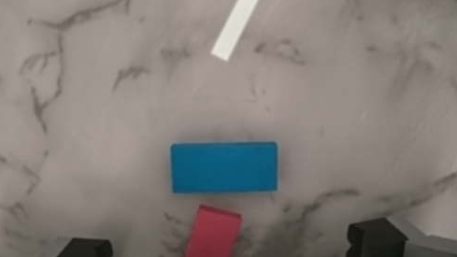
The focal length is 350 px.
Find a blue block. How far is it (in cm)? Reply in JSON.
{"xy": [227, 169], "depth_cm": 13.8}
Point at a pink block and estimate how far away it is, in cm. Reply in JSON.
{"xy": [210, 252], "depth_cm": 14.2}
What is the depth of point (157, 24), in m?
0.141
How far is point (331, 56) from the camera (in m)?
0.142
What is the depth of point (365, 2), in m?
0.140
